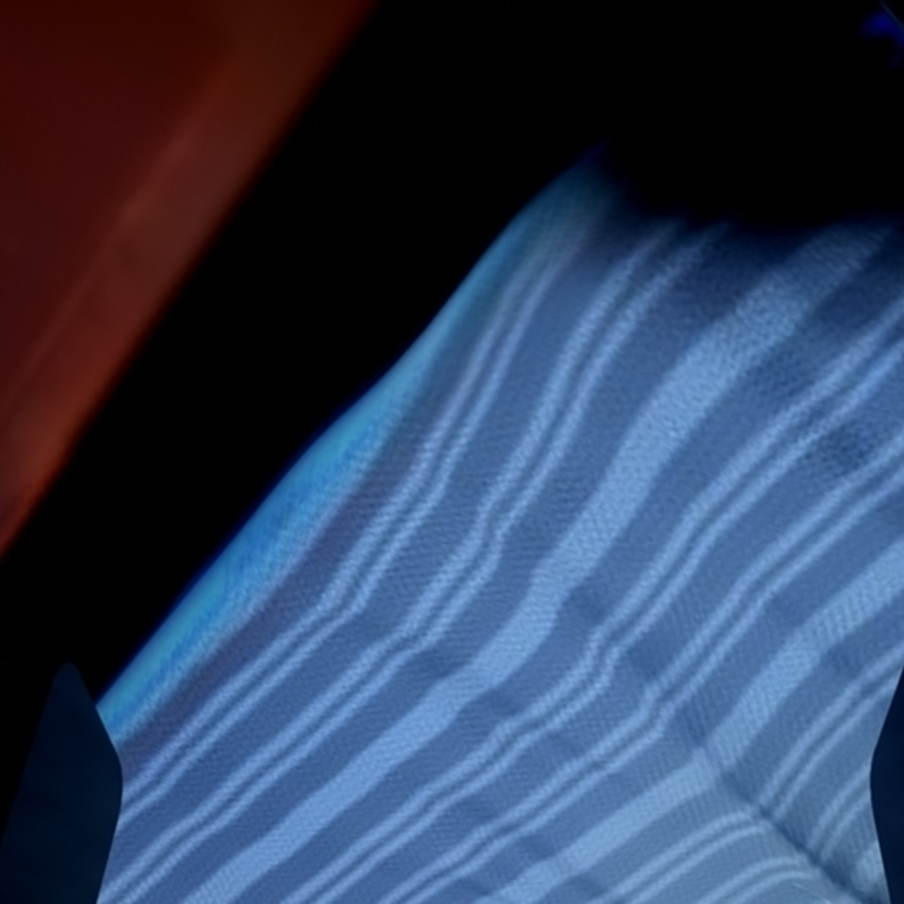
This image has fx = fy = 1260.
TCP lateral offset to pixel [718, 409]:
right 6.6 centimetres
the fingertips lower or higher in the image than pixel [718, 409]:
lower
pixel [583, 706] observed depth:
53.0 centimetres
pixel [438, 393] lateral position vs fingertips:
left 3.6 centimetres
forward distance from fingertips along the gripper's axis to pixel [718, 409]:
25.8 centimetres
